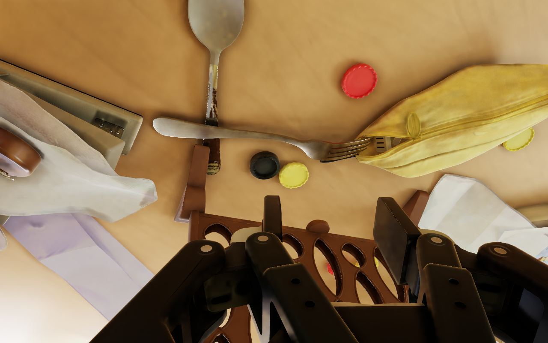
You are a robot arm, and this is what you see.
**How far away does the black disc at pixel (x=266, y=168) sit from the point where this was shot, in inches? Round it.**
approximately 15 inches

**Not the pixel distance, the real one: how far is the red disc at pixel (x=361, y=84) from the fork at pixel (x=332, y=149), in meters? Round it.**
approximately 0.06 meters

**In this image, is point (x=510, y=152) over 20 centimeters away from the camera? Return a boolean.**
true

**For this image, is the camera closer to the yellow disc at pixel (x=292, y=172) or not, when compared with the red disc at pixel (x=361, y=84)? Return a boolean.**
false

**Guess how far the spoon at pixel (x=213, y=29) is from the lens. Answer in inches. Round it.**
approximately 11 inches

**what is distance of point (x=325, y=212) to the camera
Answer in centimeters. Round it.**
approximately 43 centimeters

